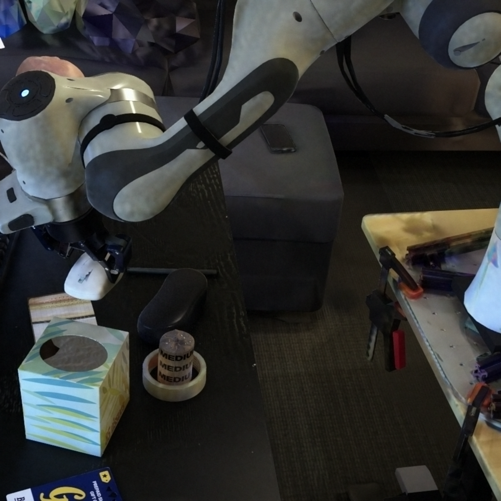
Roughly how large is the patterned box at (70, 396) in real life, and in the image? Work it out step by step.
Actual size ≈ 16.8 cm
Edges: (60, 446), (86, 323)
Size in the image = √((86 − 60)² + (446 − 323)²) = 126 px
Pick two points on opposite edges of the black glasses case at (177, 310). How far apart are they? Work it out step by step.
Actual size ≈ 7.4 cm
Edges: (156, 294), (193, 321)
Size in the image = √((193 − 156)² + (321 − 294)²) = 46 px
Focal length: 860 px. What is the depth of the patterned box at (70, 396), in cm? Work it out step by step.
Depth = focal length × actual size ÷ size in the image = 860 × 16.8 ÷ 126 = 114.7 cm
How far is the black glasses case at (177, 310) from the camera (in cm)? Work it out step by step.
Depth = focal length × actual size ÷ size in the image = 860 × 7.4 ÷ 46 = 138.3 cm
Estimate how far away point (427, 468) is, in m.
2.117
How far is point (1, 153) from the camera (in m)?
1.756
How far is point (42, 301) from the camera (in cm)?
140.8
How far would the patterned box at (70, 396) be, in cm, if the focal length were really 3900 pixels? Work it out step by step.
Depth = focal length × actual size ÷ size in the image = 3900 × 16.8 ÷ 126 = 520.0 cm
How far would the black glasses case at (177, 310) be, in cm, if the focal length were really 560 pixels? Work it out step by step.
Depth = focal length × actual size ÷ size in the image = 560 × 7.4 ÷ 46 = 90.1 cm
